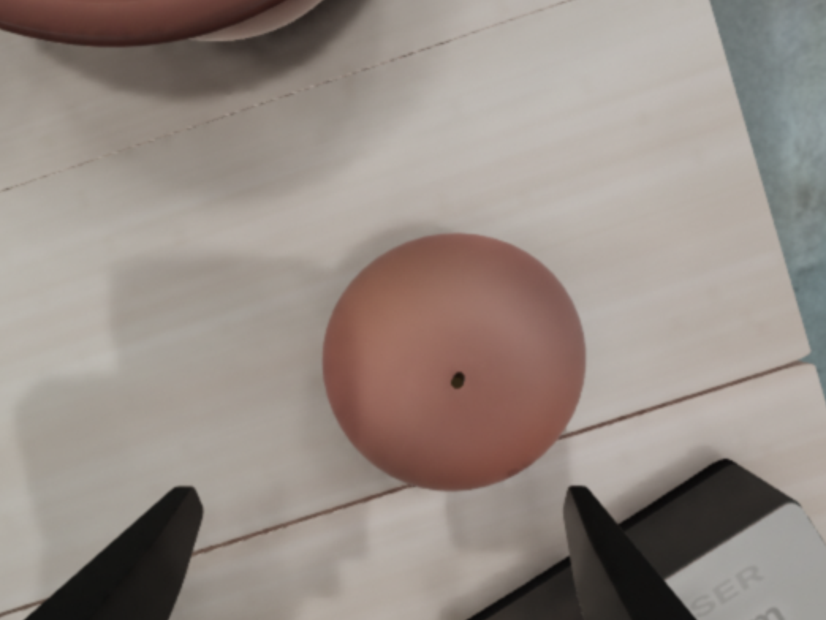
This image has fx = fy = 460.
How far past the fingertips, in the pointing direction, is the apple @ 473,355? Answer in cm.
1.3 cm in the pointing direction.

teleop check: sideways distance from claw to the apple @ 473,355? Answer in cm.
From here, 2.1 cm right.

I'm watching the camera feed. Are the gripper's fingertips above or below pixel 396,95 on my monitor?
The gripper's fingertips appear below pixel 396,95 in the 2D image.

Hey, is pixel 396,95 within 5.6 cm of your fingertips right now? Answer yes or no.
no

